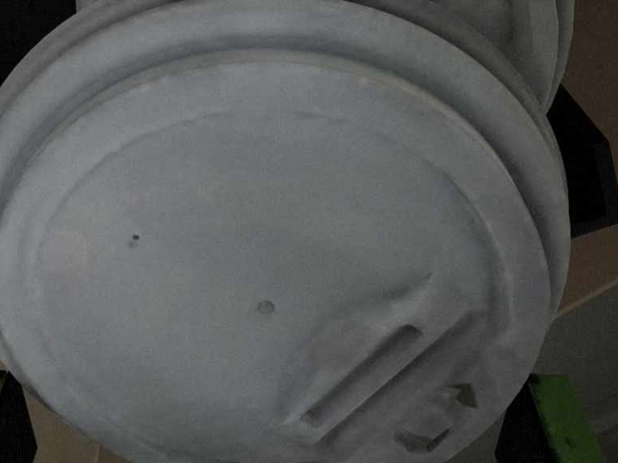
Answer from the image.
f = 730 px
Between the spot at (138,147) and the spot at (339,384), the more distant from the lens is the spot at (339,384).
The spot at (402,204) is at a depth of 9 cm.
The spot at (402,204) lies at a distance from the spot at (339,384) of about 3 cm.
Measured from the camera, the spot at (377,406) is 12 cm away.
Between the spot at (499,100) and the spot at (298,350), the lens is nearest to the spot at (499,100).
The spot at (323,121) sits 9 cm from the camera.
